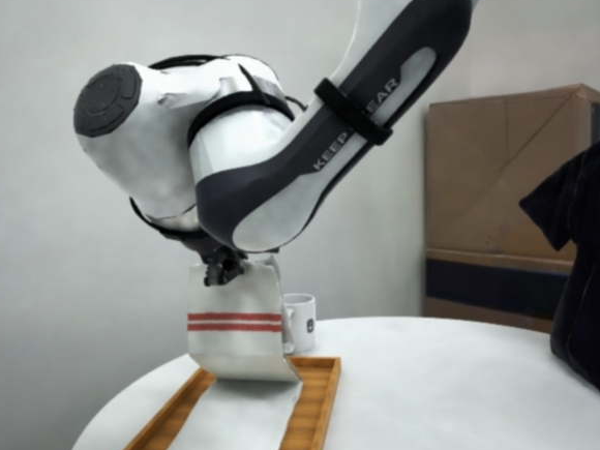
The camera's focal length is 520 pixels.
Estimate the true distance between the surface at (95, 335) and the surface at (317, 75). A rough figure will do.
0.95 metres
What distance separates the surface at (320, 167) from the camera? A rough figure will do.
0.38 metres
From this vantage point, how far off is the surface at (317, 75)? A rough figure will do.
1.55 metres
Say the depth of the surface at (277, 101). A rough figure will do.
0.43 metres
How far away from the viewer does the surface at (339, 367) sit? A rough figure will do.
0.86 metres
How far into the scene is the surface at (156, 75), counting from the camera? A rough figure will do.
0.42 metres
